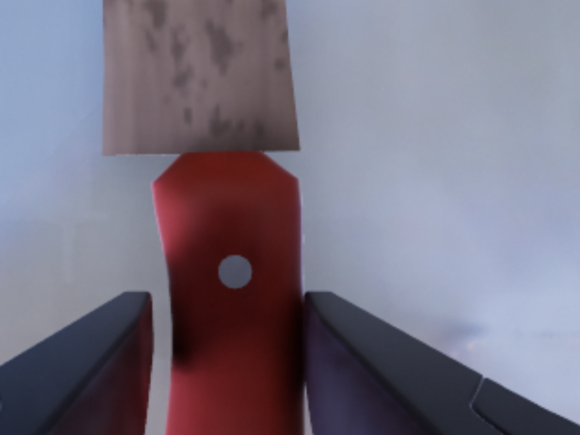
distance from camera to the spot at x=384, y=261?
The camera is 14.5 cm from the spot at x=384, y=261.
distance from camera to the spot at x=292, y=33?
The camera is 13.9 cm from the spot at x=292, y=33.
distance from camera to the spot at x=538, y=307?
The camera is 15.3 cm from the spot at x=538, y=307.
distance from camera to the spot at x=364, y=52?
The camera is 14.2 cm from the spot at x=364, y=52.
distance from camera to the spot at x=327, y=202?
The camera is 14.2 cm from the spot at x=327, y=202.
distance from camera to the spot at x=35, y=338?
The camera is 13.0 cm from the spot at x=35, y=338.
